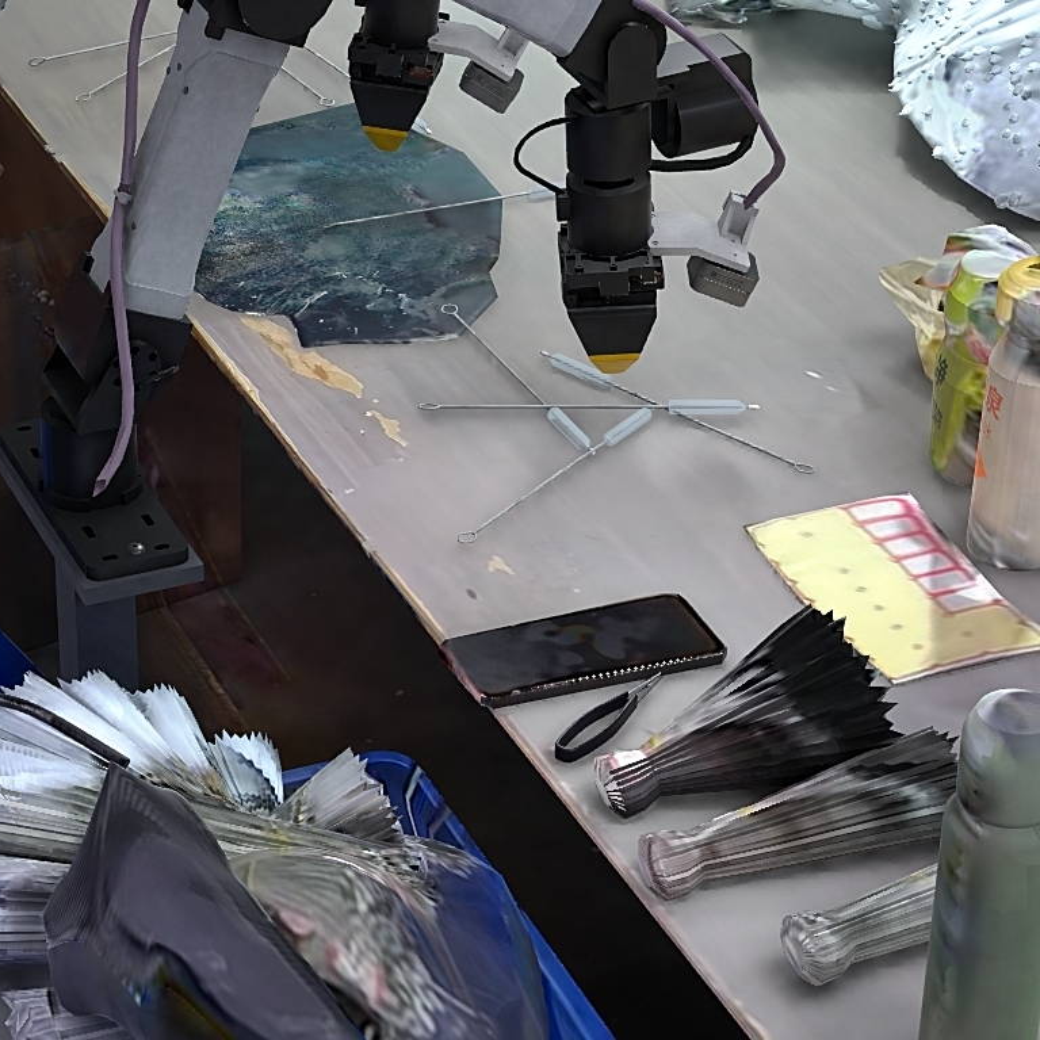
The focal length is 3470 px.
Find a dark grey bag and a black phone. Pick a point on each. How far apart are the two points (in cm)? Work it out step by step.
Dark grey bag: pixel (165, 886), depth ≈ 193.8 cm
Black phone: pixel (620, 657), depth ≈ 213.1 cm
Offset across the image ≈ 29.5 cm
Depth offset = 213.1 - 193.8 = 19.3 cm
Total distance = √(offset across the image² + depth offset²) = √(29.5² + 19.3²) = 35.3 cm
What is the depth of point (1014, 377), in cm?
216.9
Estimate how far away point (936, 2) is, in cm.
282.3
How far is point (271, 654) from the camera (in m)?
3.389
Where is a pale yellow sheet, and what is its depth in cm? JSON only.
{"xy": [935, 622], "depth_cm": 217.8}
